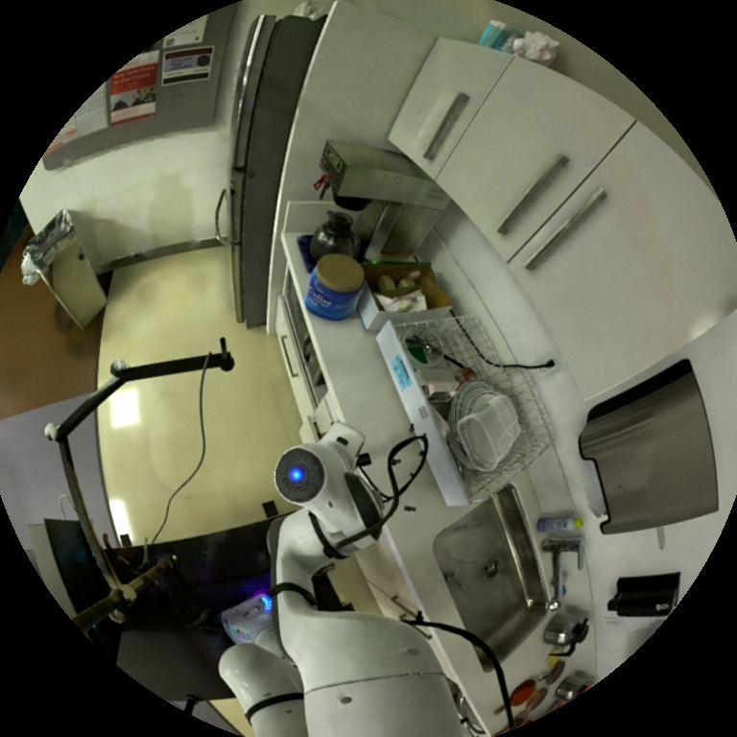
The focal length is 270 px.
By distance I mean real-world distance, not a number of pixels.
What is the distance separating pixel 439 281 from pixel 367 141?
673mm

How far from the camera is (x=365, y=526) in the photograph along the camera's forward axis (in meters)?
0.306

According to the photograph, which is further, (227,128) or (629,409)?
(227,128)

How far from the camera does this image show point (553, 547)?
2.275 ft

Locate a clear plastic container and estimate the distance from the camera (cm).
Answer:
[482,445], 72.6 cm

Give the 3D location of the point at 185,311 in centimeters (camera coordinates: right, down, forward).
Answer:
(-126.5, -39.5, 153.1)

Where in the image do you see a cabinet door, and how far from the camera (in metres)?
(610, 261), 0.309 metres

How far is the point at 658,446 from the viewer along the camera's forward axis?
0.322 metres

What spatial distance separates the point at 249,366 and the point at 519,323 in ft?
4.811

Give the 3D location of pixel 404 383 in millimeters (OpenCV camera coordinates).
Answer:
(102, 42, 756)

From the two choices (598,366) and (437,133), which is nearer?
(598,366)

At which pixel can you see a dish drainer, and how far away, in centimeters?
[396, 368], 77.8 centimeters

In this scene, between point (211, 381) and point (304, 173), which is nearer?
point (304, 173)

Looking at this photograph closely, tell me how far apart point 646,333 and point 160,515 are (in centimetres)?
194.9

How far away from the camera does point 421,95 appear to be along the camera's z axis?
514mm

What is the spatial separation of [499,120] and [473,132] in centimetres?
8.5

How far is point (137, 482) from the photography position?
100.7 centimetres

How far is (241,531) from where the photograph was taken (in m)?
0.596

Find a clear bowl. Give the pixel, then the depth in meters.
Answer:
[410, 339], 0.897 meters

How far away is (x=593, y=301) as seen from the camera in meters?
0.362

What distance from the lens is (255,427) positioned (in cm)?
141.2
